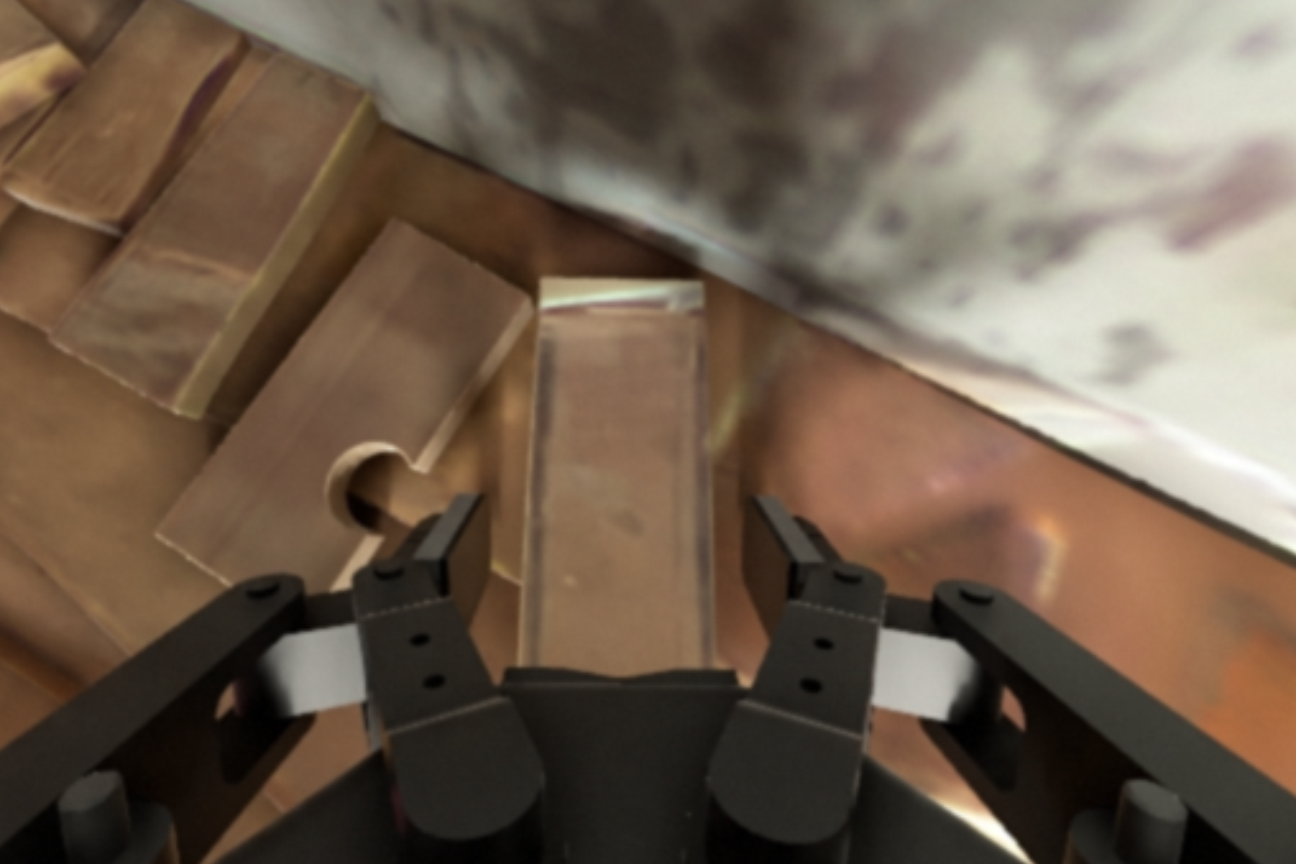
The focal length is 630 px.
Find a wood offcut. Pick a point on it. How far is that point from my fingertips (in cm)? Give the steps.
Where the fingertips would meet: at (616, 537), depth ≈ 15.1 cm
Wood offcut: at (591, 438), depth ≈ 15.1 cm
Forward = object depth − fingertip depth = 15.1 − 15.1 = 0.0 cm
Right of the fingertips ≈ -0.6 cm
Down from the fingertips ≈ -2.3 cm
Distance = √(forward² + right² + down²) = √(0.0² + (-0.6)² + (-2.3)²) = 2.4 cm
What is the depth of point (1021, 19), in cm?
7.9
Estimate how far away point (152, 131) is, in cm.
17.3
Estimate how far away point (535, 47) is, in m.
0.13
